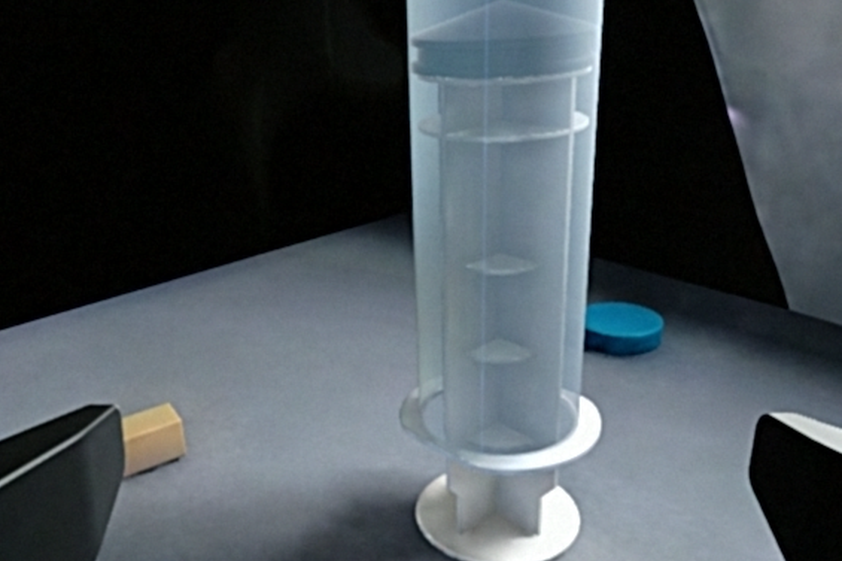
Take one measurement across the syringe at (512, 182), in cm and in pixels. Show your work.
Actual size ≈ 6.4 cm
Opposite edges: (413, 181), (591, 183)
Size in the image = √((591 − 413)² + (183 − 181)²) = 178 px
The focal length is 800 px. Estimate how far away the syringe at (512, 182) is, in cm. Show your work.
Depth = focal length × actual size ÷ size in the image = 800 × 6.4 ÷ 178 = 28.8 cm
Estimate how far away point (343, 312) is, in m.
0.596
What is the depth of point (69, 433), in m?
0.096
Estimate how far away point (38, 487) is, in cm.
8.7
